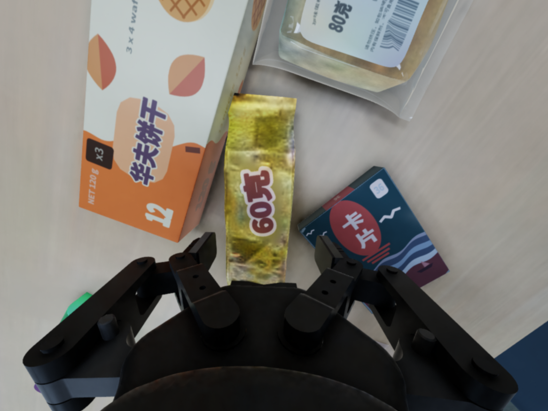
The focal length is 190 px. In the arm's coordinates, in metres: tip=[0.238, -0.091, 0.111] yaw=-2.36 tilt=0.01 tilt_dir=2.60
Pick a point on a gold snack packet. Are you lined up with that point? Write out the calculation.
Gold snack packet: pixel (256, 244)
Going straight down, the gripper lands at: (265, 235)
Error right in the picture ≈ -0.008 m
Error up in the picture ≈ -0.009 m
Picture right, in the arm's axes = (cos(yaw), sin(yaw)) = (cos(-2.36), sin(-2.36)) = (-0.710, -0.704)
Picture up, in the arm's axes = (-sin(yaw), cos(yaw)) = (0.704, -0.710)
Move = error right × picture right + error up × picture up = -0.008 × (-0.710, -0.704) + (-0.009) × (0.704, -0.710) = (-0.001, 0.012) m
Target = tip + move = (0.238, -0.091) + (-0.001, 0.012) = (0.237, -0.079) m
Length of the move = √((-0.001)² + 0.012²) = 0.012 m
Lined up (within 0.02 m)? 0.012 < 0.02, so yes
